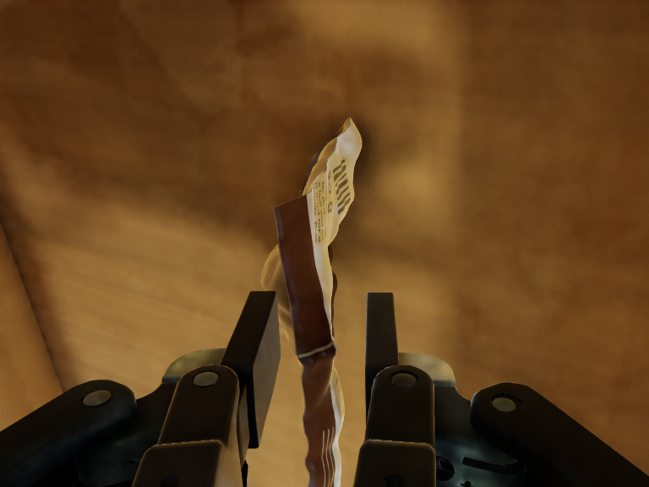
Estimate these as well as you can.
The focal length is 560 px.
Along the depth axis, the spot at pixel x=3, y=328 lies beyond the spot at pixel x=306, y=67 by 0.167 m.
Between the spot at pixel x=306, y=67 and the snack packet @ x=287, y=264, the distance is 0.091 m.
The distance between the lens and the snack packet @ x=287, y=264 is 0.129 m.
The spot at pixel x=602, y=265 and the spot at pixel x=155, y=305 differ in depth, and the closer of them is the spot at pixel x=602, y=265.
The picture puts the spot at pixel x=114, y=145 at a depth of 0.262 m.
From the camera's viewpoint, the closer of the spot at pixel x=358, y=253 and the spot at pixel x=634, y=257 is the spot at pixel x=634, y=257.
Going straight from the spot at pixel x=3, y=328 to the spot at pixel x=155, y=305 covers 0.125 m.
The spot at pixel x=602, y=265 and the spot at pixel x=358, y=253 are 0.087 m apart.
